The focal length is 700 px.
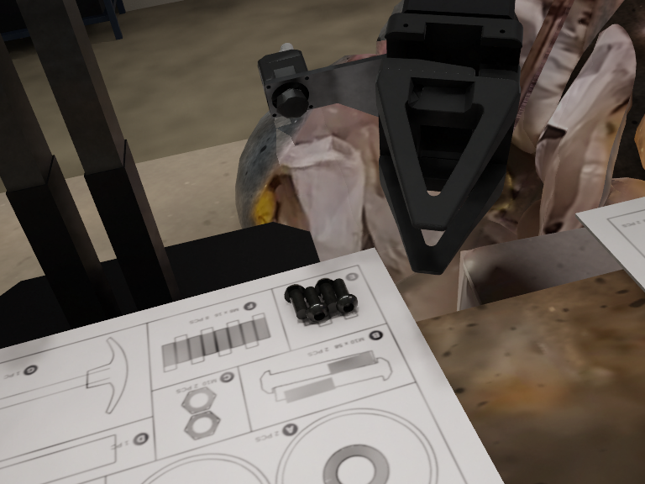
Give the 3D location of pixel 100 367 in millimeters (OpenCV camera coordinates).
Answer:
(-130, 74, 416)

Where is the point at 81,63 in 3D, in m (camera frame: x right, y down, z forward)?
(-0.270, -0.199, 0.794)

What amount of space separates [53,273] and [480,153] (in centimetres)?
75.7

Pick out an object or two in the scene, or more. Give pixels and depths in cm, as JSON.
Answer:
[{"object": "short bolt", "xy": [327, 289], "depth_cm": 42.7}]

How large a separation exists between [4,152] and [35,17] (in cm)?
16.8

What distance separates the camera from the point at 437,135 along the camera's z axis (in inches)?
15.48

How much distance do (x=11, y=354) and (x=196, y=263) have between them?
2.800ft

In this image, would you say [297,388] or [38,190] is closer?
[297,388]

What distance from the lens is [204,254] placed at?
1.309 metres

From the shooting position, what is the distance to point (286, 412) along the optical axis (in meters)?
0.367

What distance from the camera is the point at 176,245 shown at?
1345 mm

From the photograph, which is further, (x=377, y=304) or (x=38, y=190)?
(x=38, y=190)

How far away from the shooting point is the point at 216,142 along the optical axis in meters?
2.240

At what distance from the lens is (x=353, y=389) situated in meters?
0.372

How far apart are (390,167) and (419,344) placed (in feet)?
0.328

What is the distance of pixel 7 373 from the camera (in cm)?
42.4

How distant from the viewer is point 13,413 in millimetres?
396

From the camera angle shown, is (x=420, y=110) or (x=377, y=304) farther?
(x=377, y=304)
